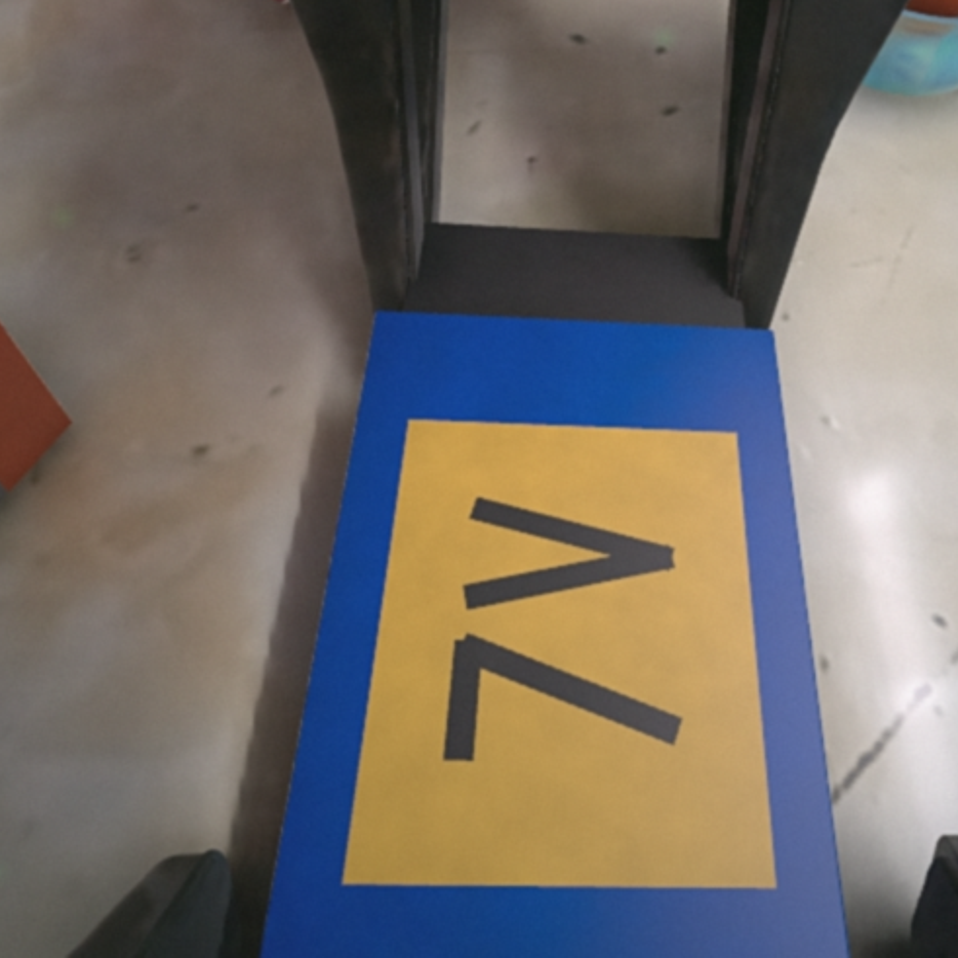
1. Which is closer to the end-of-arm tool, point <535, 633> or point <231, 270>?
point <535, 633>
2. How far is point <859, 843> displaced sideways from the gripper fingers? I need it in cm.
right 3.3cm
3. Ignoring left-right and up-down, how far ahead of the fingers along the approach axis is point <859, 843>? I need it in cm.
approx. 1.1cm
